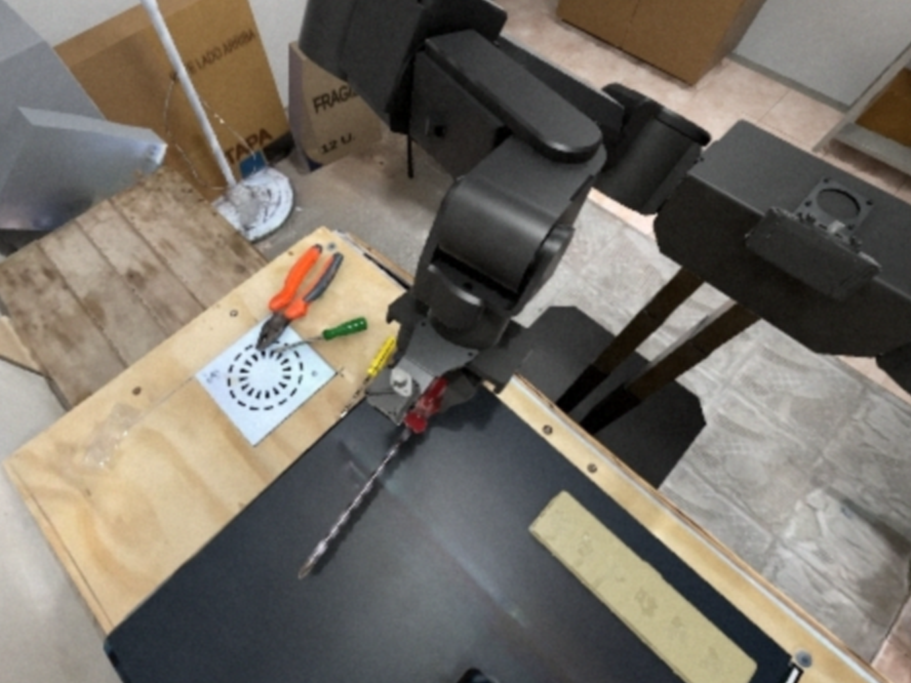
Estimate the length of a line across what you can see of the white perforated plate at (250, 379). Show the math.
Real size ~ 14.4 cm
Opposite edges: (224, 411), (299, 345)
Apparent size = sqrt((299 - 224)**2 + (411 - 345)**2) = 100 px
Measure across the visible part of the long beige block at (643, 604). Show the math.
Real size ~ 4.8 cm
Opposite edges: (625, 624), (665, 581)
Apparent size = sqrt((665 - 625)**2 + (624 - 581)**2) = 59 px
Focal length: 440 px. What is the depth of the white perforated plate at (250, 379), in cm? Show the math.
Depth = focal length * real size / apparent size = 440 * 14.4 / 100 = 63.4 cm
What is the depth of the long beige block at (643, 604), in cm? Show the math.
Depth = focal length * real size / apparent size = 440 * 4.8 / 59 = 35.8 cm
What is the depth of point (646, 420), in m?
1.358
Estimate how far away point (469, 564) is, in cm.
38.8
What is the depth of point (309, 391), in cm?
64.5
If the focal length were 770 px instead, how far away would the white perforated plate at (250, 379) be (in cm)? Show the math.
Depth = focal length * real size / apparent size = 770 * 14.4 / 100 = 110.9 cm
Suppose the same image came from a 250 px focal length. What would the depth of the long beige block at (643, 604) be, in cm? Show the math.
Depth = focal length * real size / apparent size = 250 * 4.8 / 59 = 20.3 cm
